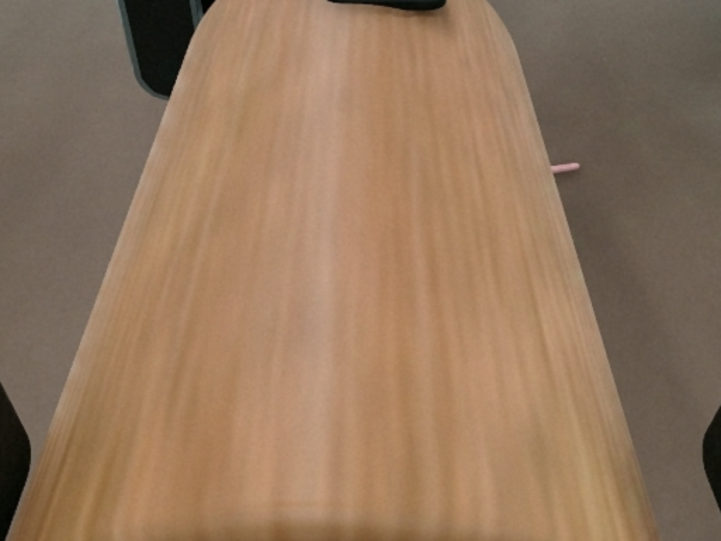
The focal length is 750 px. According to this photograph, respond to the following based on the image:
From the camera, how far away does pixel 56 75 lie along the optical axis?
1.885 feet

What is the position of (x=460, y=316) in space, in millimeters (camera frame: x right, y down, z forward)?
(11, 5, 81)

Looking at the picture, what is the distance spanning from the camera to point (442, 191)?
97 millimetres

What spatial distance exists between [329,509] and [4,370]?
0.352 metres

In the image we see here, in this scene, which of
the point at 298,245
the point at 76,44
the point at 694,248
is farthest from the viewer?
the point at 76,44

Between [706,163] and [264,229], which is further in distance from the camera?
[706,163]

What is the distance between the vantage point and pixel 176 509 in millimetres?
65

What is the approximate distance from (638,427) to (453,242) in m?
0.295

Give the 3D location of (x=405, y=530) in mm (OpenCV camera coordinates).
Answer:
(4, 22, 63)

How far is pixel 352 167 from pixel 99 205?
399 mm

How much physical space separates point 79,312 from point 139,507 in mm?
355

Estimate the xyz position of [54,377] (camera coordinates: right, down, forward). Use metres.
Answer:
(-0.150, 0.052, 0.367)

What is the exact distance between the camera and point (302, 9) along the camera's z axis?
131mm

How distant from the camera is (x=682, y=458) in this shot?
338 mm

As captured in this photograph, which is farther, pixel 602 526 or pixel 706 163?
pixel 706 163

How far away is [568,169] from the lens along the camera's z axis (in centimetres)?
48.7

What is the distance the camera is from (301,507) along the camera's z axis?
6.3 cm

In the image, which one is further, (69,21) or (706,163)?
(69,21)

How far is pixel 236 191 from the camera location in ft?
0.317

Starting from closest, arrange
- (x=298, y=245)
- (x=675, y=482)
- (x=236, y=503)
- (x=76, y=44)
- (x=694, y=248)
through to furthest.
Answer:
(x=236, y=503), (x=298, y=245), (x=675, y=482), (x=694, y=248), (x=76, y=44)

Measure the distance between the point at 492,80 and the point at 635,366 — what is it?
0.283m

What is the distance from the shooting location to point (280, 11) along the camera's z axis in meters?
0.133

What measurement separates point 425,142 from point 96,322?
50 mm
